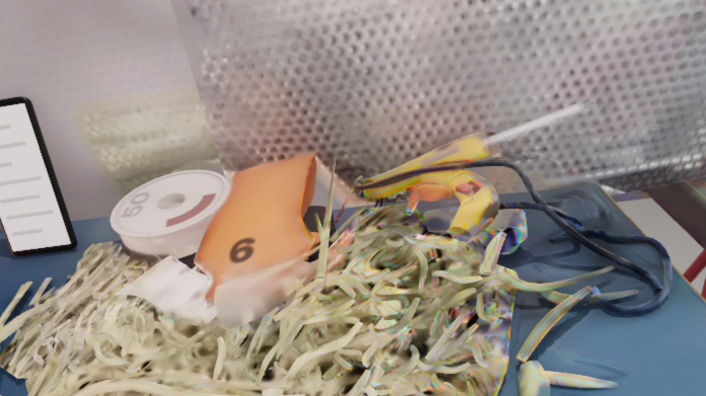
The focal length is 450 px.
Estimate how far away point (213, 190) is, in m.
0.43
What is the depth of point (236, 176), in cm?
42.6
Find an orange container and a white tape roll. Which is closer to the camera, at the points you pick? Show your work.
Orange container: pixel (257, 279), depth ~ 32.4 cm
White tape roll: pixel (142, 226), depth ~ 39.9 cm
Comparison: 32.4 < 39.9
Closer to the camera: orange container
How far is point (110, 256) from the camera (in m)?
0.44
